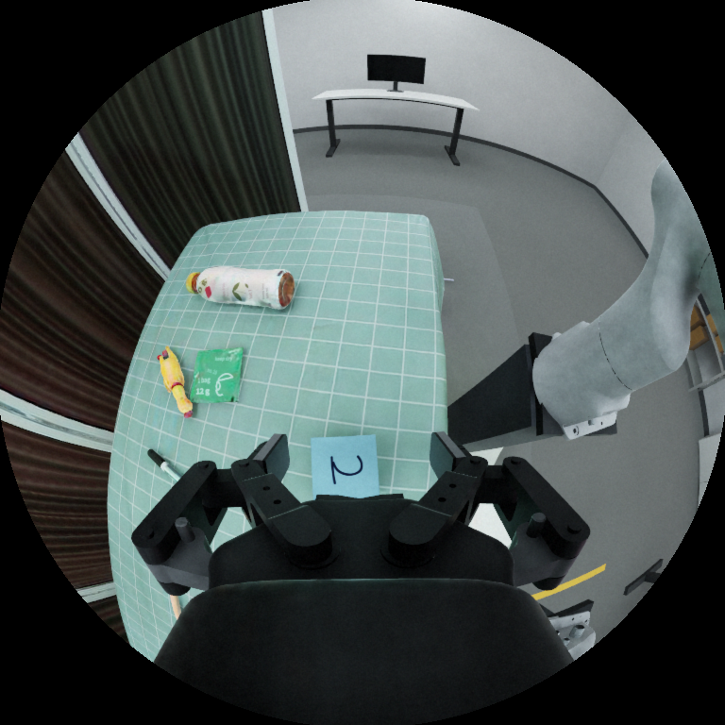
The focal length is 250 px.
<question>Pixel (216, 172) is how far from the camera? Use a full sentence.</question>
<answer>Along the camera's viewing axis, pixel (216, 172) is 53.3 cm out.</answer>
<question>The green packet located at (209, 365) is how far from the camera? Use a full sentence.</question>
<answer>Along the camera's viewing axis, the green packet located at (209, 365) is 35.2 cm out.</answer>
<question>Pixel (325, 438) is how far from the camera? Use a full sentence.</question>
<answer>Along the camera's viewing axis, pixel (325, 438) is 25.5 cm out.</answer>
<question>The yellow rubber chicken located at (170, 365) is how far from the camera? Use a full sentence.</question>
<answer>Along the camera's viewing axis, the yellow rubber chicken located at (170, 365) is 32.5 cm out.</answer>
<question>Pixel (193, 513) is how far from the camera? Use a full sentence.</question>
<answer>Along the camera's viewing axis, pixel (193, 513) is 6.4 cm out.</answer>
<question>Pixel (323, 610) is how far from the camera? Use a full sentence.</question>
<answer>Along the camera's viewing axis, pixel (323, 610) is 1.8 cm out.</answer>
